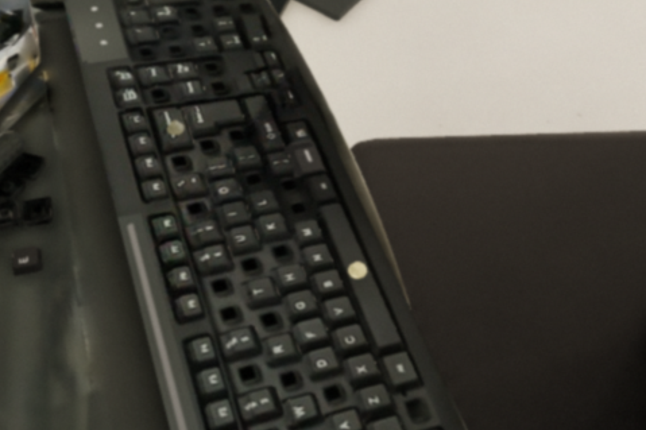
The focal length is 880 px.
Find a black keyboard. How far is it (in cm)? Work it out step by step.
Position in the image: (321, 343)
Edges: (133, 284), (370, 224)
Span in the image = √((370 - 133)² + (284 - 224)²) = 244 px
Physical span ≈ 14.2 cm
Depth = focal length × physical span / span in the image = 880 × 14.2 / 244 = 51.2 cm
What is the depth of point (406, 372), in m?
0.469
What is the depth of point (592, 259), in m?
0.758
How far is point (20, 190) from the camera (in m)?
0.549
